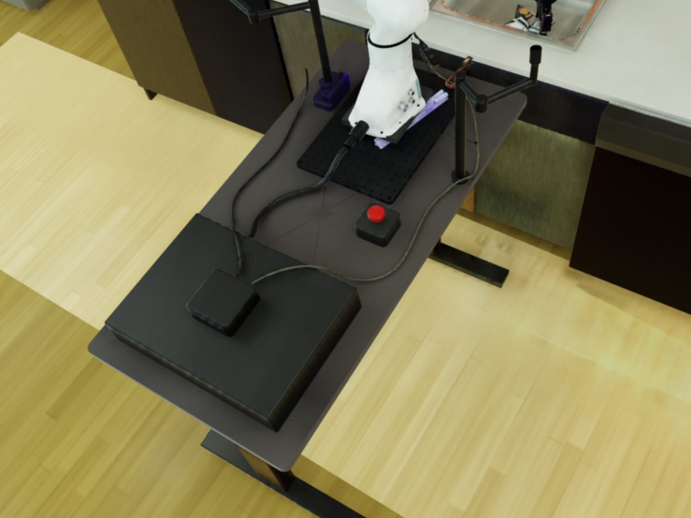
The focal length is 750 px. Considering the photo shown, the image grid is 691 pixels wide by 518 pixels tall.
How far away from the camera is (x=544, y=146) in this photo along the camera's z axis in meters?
2.297

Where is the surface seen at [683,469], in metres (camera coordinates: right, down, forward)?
(1.031, 0.642, 2.295)

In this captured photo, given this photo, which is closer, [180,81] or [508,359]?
[508,359]

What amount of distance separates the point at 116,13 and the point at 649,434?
2.524 metres

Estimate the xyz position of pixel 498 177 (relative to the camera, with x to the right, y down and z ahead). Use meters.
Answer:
(0.521, -0.275, 2.540)

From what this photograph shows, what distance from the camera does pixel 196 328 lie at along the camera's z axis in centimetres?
168.7

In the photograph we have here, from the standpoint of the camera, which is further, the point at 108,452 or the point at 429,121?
the point at 108,452

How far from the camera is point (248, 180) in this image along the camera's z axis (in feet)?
6.628

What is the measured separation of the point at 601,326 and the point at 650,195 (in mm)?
610

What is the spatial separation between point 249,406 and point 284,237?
19.76 inches

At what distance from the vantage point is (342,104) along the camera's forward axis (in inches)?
84.15

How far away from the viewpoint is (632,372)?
248.2cm

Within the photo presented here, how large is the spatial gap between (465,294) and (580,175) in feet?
2.076

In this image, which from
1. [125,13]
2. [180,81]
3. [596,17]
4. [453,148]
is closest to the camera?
[453,148]

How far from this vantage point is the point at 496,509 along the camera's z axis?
7.548 ft

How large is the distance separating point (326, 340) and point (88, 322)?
1.537 meters

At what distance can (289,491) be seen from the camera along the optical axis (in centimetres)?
235.1

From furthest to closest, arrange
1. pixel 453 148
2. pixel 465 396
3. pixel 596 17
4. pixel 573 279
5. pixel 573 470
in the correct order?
pixel 573 279 > pixel 465 396 > pixel 573 470 > pixel 596 17 > pixel 453 148

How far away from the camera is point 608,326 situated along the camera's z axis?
2582mm

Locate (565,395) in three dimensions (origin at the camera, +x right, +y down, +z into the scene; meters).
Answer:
(0.722, 0.448, 2.469)

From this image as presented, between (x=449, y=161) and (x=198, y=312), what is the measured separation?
30.47 inches

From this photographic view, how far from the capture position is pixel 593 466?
2.333 m

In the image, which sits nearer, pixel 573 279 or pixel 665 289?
pixel 665 289
